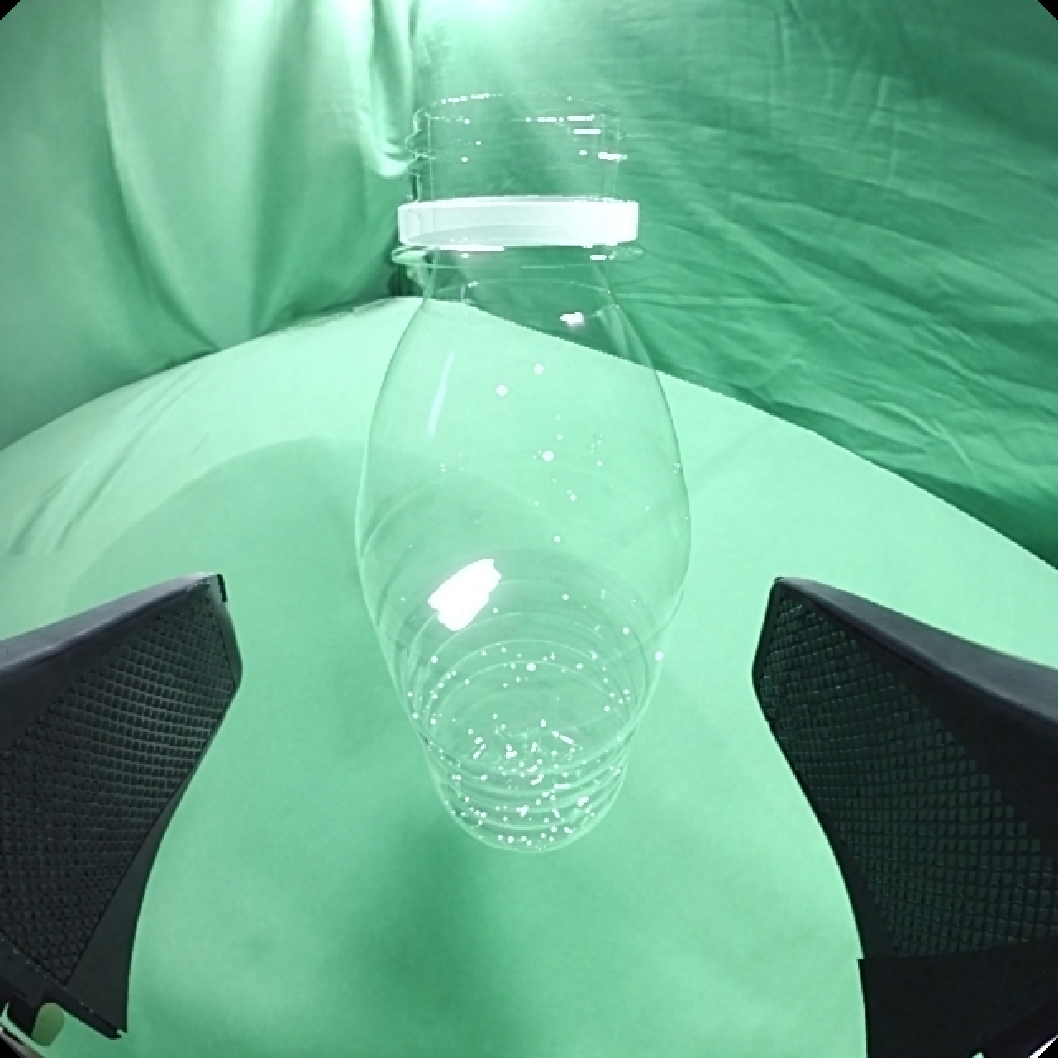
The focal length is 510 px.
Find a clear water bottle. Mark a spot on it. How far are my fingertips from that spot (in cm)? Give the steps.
Where the fingertips would meet: at (500, 643), depth ≈ 7.5 cm
Clear water bottle: at (511, 374), depth ≈ 5.4 cm
Forward = object depth - fingertip depth = 5.4 - 7.5 = -2.1 cm
Right of the fingertips ≈ 0.2 cm
Down from the fingertips ≈ -3.4 cm
Distance = √(forward² + right² + down²) = √((-2.1)² + 0.2² + (-3.4)²) = 4.0 cm
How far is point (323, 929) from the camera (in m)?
0.113
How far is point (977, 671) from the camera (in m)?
0.035
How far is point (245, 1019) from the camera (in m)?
0.084
